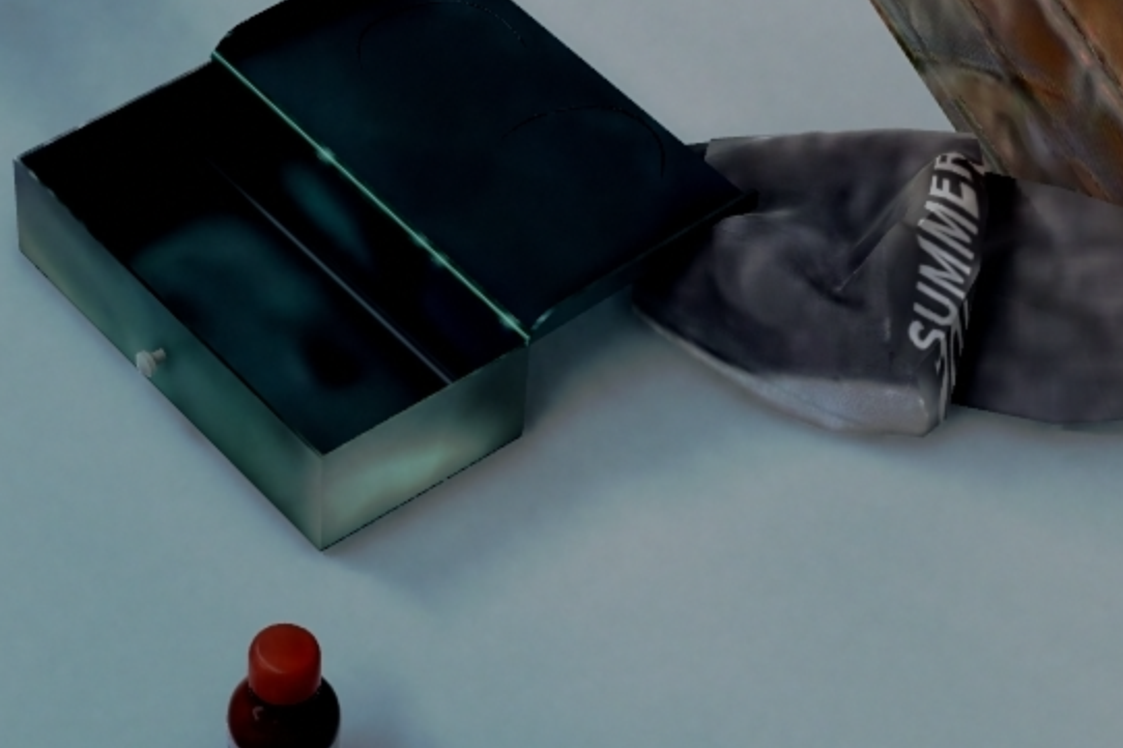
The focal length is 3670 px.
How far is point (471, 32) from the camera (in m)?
1.800
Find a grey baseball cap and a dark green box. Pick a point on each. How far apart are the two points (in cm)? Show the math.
Grey baseball cap: at (918, 318), depth ≈ 166.4 cm
Dark green box: at (402, 94), depth ≈ 177.1 cm
Difference across the image ≈ 25.8 cm
Depth difference = 177.1 - 166.4 = 10.7 cm
Total distance = √(difference across the image² + depth difference²) = √(25.8² + 10.7²) = 27.9 cm
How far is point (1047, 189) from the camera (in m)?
1.728
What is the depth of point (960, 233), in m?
1.645
